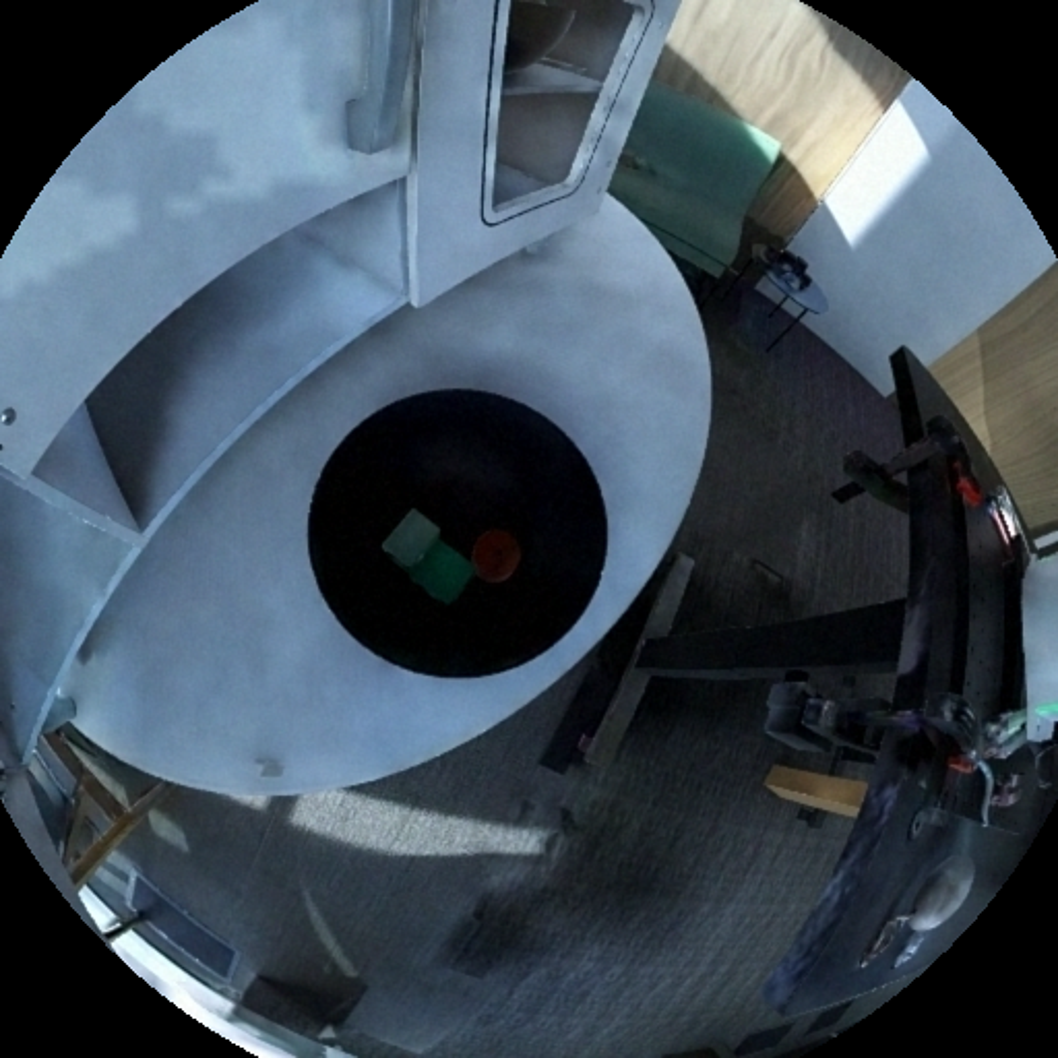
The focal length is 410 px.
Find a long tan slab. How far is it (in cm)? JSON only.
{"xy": [844, 800], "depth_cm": 65.9}
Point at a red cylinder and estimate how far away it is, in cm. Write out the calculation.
Position in the image: (503, 558)
Opposite edges: (478, 539), (512, 573)
Apparent size = √((512 - 478)² + (573 - 539)²) = 48 px
True size ≈ 3.0 cm
Depth = focal length · true size / apparent size = 410 · 3.0 / 48 = 25.6 cm
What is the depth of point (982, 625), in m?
0.164
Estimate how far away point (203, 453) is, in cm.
19.1
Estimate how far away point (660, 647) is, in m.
0.841
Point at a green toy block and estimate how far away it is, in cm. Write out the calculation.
Position in the image: (445, 573)
Opposite edges: (427, 592), (458, 553)
Apparent size = √((458 - 427)² + (592 - 553)²) = 50 px
True size ≈ 3.1 cm
Depth = focal length · true size / apparent size = 410 · 3.1 / 50 = 25.4 cm
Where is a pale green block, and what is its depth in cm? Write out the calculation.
Position in the image: (420, 527)
Opposite edges: (393, 561), (428, 518)
Apparent size = √((428 - 393)² + (561 - 518)²) = 55 px
True size ≈ 3.5 cm
Depth = focal length · true size / apparent size = 410 · 3.5 / 55 = 26.1 cm
